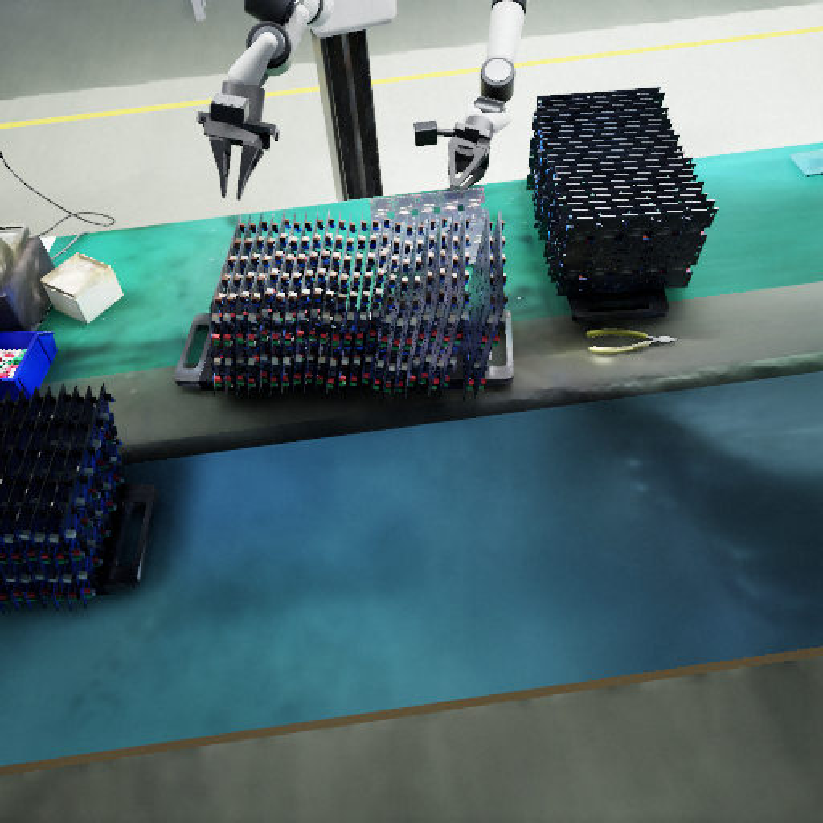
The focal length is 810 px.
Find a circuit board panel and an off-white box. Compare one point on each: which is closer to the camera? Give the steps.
Circuit board panel: at (333, 360), depth ≈ 108.3 cm
Off-white box: at (74, 285), depth ≈ 127.6 cm
Depths: 108.3 < 127.6
Closer to the camera: circuit board panel
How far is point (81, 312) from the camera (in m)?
1.27
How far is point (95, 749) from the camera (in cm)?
84.2
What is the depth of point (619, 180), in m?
1.15
